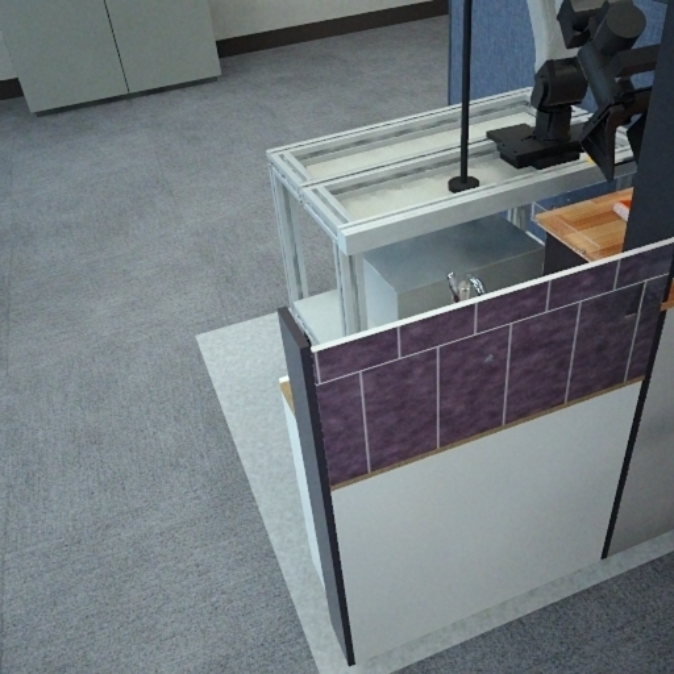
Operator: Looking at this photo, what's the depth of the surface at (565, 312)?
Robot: Approximately 85 centimeters.
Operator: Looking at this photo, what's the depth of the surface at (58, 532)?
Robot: Approximately 141 centimeters.
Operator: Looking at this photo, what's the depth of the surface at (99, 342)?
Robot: Approximately 192 centimeters.
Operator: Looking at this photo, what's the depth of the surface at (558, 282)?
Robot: Approximately 81 centimeters.
